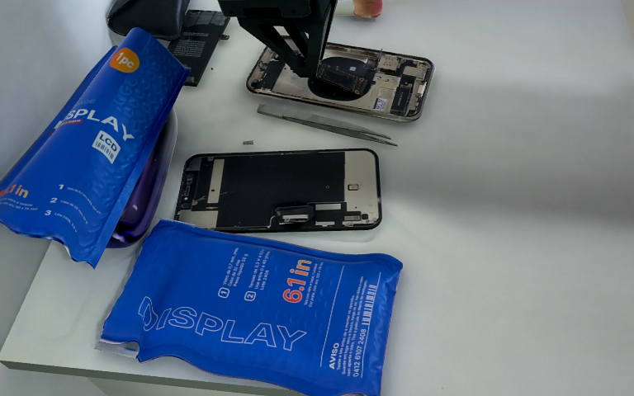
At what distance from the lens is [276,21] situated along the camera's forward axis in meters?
0.406

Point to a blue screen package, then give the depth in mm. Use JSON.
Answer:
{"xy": [255, 329], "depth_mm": 338}

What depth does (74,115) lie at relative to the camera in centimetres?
37.4

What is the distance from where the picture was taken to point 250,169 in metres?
0.433

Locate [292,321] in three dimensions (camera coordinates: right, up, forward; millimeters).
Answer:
(-14, -73, 340)

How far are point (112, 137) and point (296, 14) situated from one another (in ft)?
0.470

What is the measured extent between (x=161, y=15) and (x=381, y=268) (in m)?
0.328

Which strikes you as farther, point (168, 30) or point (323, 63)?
point (168, 30)

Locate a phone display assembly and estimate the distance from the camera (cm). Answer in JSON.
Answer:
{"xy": [335, 195], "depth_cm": 41.3}

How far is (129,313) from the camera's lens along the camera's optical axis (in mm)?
349

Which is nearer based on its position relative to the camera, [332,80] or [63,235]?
[63,235]

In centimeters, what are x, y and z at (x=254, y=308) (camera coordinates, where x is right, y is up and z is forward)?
(-3.8, -6.7, 34.7)

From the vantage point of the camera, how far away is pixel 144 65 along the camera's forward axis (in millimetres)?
398

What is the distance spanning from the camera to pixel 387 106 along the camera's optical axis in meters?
0.465

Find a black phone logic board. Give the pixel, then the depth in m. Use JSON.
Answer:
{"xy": [325, 77], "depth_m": 0.475}

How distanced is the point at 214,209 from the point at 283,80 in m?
0.142

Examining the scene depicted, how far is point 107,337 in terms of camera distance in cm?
34.9

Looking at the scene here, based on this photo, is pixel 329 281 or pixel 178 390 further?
pixel 178 390

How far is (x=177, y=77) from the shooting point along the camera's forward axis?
420 millimetres

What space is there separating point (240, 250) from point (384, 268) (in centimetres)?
9.4
